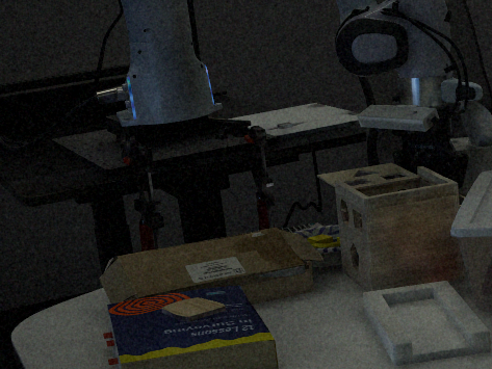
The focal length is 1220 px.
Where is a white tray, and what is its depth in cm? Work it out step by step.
Pixel: (426, 337)
Opposite edges: (374, 330), (476, 315)
Apparent size = √((476 − 374)² + (330 − 315)²) = 103 px
Physical size ≈ 13.0 cm
Depth = focal length × physical size / apparent size = 1220 × 13.0 / 103 = 154.0 cm
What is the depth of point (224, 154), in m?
2.08
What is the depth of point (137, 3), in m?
2.08
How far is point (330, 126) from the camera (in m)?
2.19
